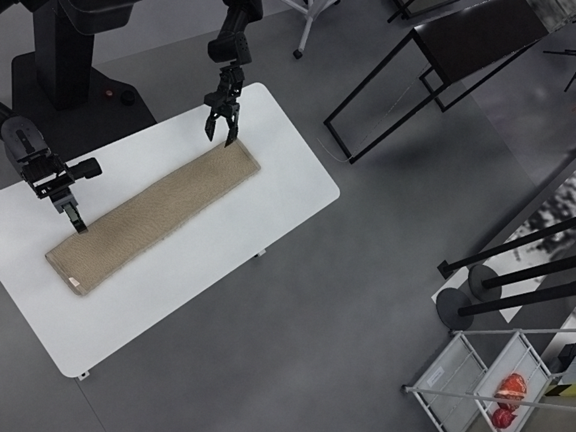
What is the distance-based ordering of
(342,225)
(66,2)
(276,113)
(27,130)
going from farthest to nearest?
(342,225), (276,113), (66,2), (27,130)

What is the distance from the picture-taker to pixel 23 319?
6.547ft

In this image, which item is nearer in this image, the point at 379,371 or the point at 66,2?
the point at 66,2

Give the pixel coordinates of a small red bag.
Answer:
(507,418)

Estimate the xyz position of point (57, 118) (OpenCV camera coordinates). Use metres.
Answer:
(-1.003, -0.423, 2.045)

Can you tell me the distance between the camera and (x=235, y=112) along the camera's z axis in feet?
5.32

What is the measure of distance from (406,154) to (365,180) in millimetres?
463

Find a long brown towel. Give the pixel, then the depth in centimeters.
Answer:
[220, 176], 172.4 centimeters

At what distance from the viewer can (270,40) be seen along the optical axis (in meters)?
3.16

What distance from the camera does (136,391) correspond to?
82.16 inches

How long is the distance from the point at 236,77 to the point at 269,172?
0.41 meters

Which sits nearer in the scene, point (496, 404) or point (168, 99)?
point (496, 404)

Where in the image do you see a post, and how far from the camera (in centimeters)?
(450, 308), 298.2 centimeters

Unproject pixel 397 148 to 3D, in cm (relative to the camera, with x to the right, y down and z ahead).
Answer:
(77.9, -48.1, 333.3)

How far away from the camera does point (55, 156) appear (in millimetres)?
1200

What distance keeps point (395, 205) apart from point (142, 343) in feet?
5.97

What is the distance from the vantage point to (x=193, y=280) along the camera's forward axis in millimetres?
1557

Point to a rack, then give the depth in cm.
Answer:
[449,386], 271.6 cm

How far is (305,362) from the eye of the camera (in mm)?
2476

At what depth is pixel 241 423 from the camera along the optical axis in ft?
7.32

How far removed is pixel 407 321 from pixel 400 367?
28.3cm
